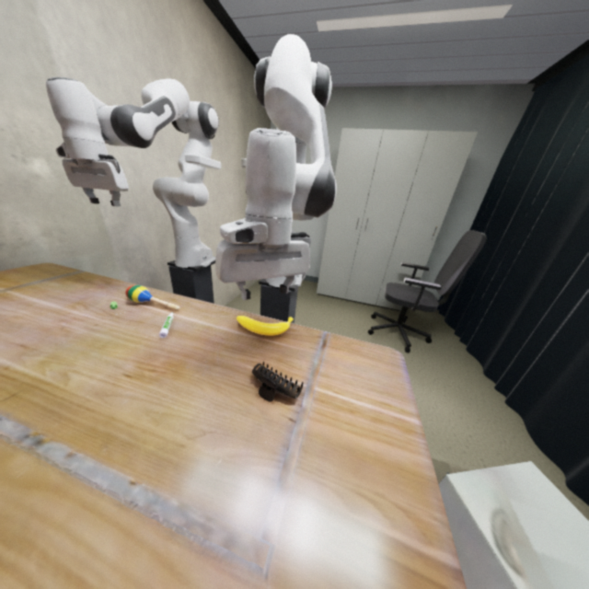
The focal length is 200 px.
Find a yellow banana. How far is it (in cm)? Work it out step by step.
Pixel: (282, 327)
Endpoints: (242, 324), (289, 326)
Span in pixels = √((289 − 242)² + (326 − 324)²) = 47 px
Actual span ≈ 13.6 cm
Depth = focal length × actual span ÷ span in pixels = 200 × 13.6 ÷ 47 = 57.9 cm
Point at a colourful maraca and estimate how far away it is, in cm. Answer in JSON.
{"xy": [140, 293], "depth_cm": 65.4}
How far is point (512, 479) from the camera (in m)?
0.812
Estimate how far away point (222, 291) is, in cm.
228.6
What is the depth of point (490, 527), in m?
0.681
